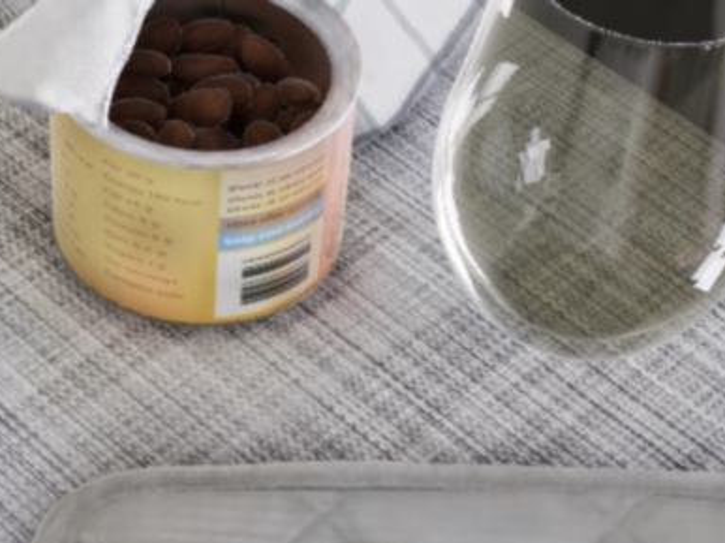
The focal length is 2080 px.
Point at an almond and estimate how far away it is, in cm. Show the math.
Pixel: (205, 108)
Edges: (197, 90), (197, 129)
Size in the image = 129 - 90 = 39 px
Actual size ≈ 1.1 cm
Depth = focal length × actual size / size in the image = 2080 × 1.1 / 39 = 58.7 cm
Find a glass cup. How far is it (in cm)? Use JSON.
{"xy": [570, 205], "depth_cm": 51.7}
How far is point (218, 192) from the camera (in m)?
0.539
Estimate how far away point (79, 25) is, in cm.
54.8
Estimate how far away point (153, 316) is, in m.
0.574
